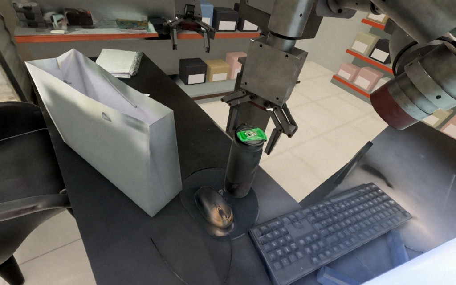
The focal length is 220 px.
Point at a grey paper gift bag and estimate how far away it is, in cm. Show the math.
Pixel: (84, 118)
Endpoints: (40, 59), (181, 180)
Size in pixels = √((181 − 40)² + (180 − 59)²) = 186 px
True size ≈ 39.3 cm
Depth = focal length × true size ÷ size in pixels = 220 × 39.3 ÷ 186 = 46.5 cm
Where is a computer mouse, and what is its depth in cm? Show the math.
Pixel: (212, 207)
Endpoints: (199, 188), (228, 225)
Size in pixels = √((228 − 199)² + (225 − 188)²) = 47 px
True size ≈ 11.0 cm
Depth = focal length × true size ÷ size in pixels = 220 × 11.0 ÷ 47 = 51.5 cm
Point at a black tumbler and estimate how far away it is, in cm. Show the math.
Pixel: (233, 186)
Endpoints: (227, 166), (255, 174)
Size in pixels = √((255 − 227)² + (174 − 166)²) = 29 px
True size ≈ 6.7 cm
Depth = focal length × true size ÷ size in pixels = 220 × 6.7 ÷ 29 = 50.8 cm
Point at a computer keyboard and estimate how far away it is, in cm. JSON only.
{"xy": [363, 221], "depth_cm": 53.5}
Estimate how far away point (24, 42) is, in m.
1.297
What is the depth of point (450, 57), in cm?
25.9
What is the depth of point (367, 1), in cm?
51.8
